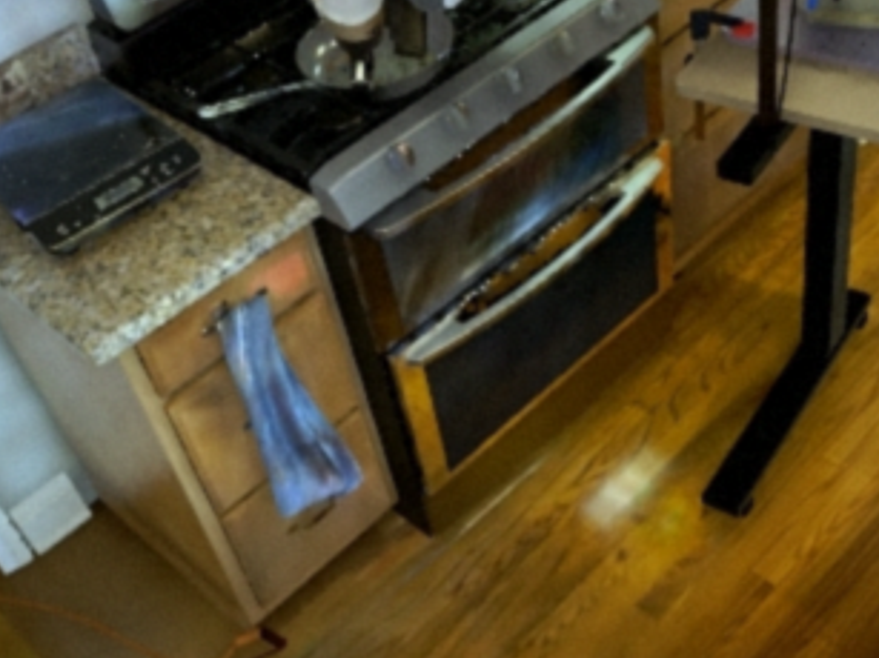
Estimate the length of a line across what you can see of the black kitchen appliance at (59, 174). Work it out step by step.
Real size ≈ 28.5 cm
Endpoints: (0, 209), (157, 118)
Size in the image = √((157 − 0)² + (209 − 118)²) = 181 px
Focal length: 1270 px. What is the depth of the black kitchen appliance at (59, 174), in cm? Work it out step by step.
Distance from the camera = focal length × real size ÷ size in the image = 1270 × 28.5 ÷ 181 = 200.0 cm
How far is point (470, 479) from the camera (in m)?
2.561
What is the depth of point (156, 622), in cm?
254.7
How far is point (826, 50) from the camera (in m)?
1.886
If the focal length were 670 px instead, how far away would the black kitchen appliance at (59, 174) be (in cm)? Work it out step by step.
Distance from the camera = focal length × real size ÷ size in the image = 670 × 28.5 ÷ 181 = 105.5 cm
